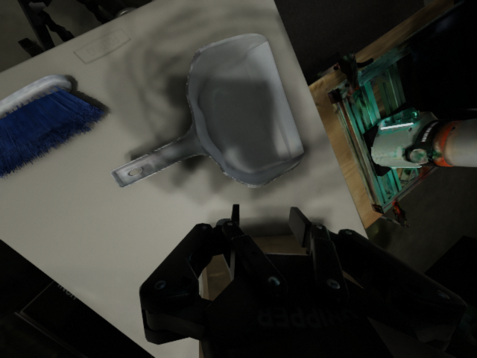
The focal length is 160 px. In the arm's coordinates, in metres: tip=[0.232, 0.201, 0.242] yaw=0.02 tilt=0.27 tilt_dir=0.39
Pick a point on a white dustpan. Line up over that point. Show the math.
White dustpan: pixel (230, 127)
Spot straight below the gripper: (230, 183)
Error right in the image ≈ -0.005 m
Error up in the image ≈ 0.111 m
Image right, in the arm's axes = (cos(yaw), sin(yaw)) = (cos(0.02), sin(0.02)) = (1.000, 0.020)
Image up, in the arm's axes = (-sin(yaw), cos(yaw)) = (-0.020, 1.000)
Move = error right * image right + error up * image up = -0.005 * (1.000, 0.020) + 0.111 * (-0.020, 1.000) = (-0.007, 0.111) m
New position = tip + move = (0.232, 0.201) + (-0.007, 0.111) = (0.225, 0.312) m
Length of the move = sqrt((-0.007)^2 + 0.111^2) = 0.111 m
Already lined up (within 0.02 m)? 0.111 >= 0.02, so no
